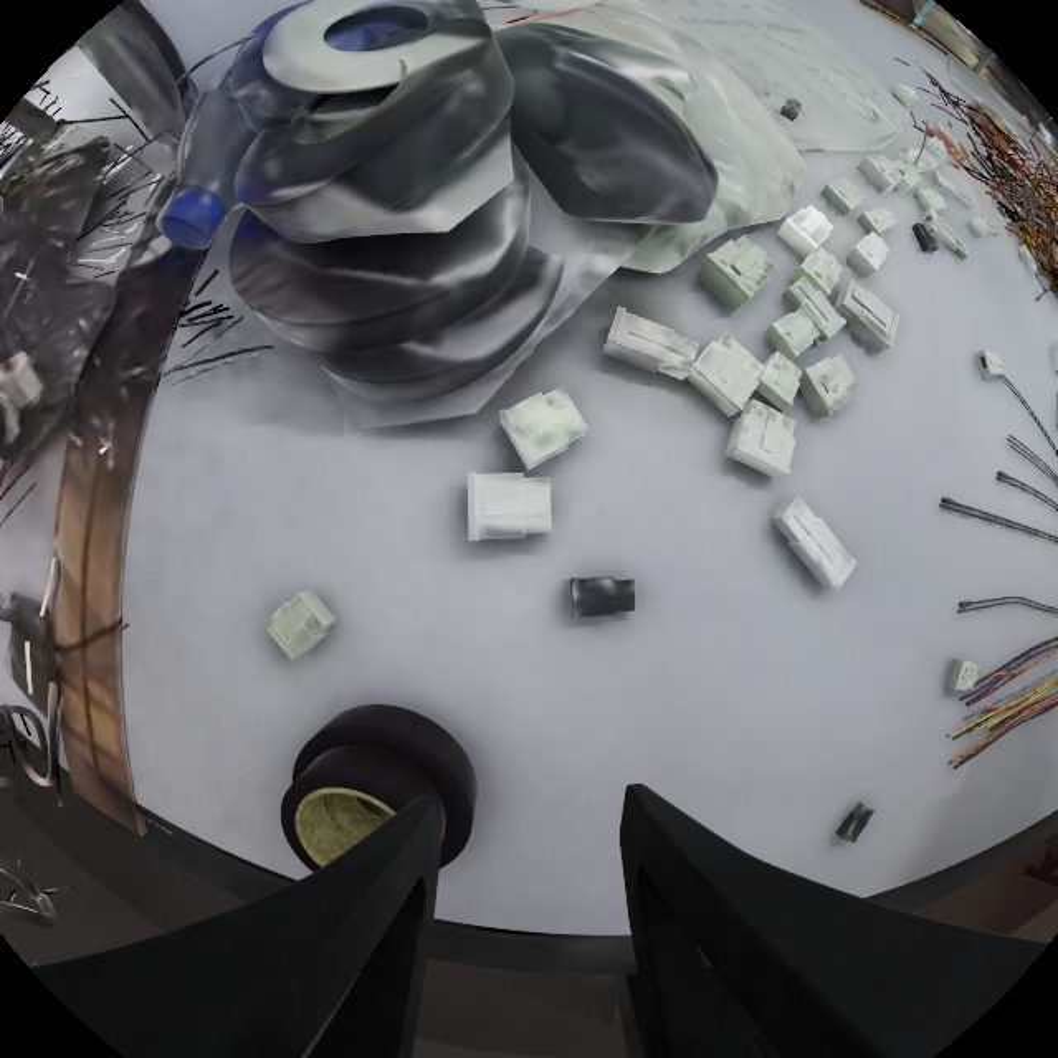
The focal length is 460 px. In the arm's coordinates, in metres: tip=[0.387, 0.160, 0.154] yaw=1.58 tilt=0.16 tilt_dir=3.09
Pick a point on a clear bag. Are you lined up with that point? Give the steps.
Clear bag: at (407, 151)
Where the gripper would land: (527, 694)
Gap right in the picture ≈ -0.027 m
Gap up in the picture ≈ 0.136 m
Picture right, in the arm's axes = (cos(yaw), sin(yaw)) = (cos(1.58), sin(1.58)) = (-0.009, 1.000)
Picture up, in the arm's axes = (-sin(yaw), cos(yaw)) = (-1.000, -0.009)
Move = gap right × picture right + gap up × picture up = -0.027 × (-0.009, 1.000) + 0.136 × (-1.000, -0.009) = (-0.136, -0.028) m
Target = tip + move = (0.387, 0.160) + (-0.136, -0.028) = (0.251, 0.132) m
Distance to move = √((-0.136)² + (-0.028)²) = 0.139 m
Lined up (within 0.02 m)? 0.139 ≥ 0.02, so no
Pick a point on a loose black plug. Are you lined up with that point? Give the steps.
Loose black plug: at (620, 590)
Where the gripper would land: (527, 694)
Gap right in the picture ≈ 0.028 m
Gap up in the picture ≈ 0.035 m
Picture right, in the arm's axes = (cos(yaw), sin(yaw)) = (cos(1.58), sin(1.58)) = (-0.009, 1.000)
Picture up, in the arm's axes = (-sin(yaw), cos(yaw)) = (-1.000, -0.009)
Move = gap right × picture right + gap up × picture up = 0.028 × (-0.009, 1.000) + 0.035 × (-1.000, -0.009) = (-0.035, 0.028) m
Target = tip + move = (0.387, 0.160) + (-0.035, 0.028) = (0.352, 0.188) m
Distance to move = √((-0.035)² + 0.028²) = 0.045 m
Lined up (within 0.02 m)? 0.045 ≥ 0.02, so no
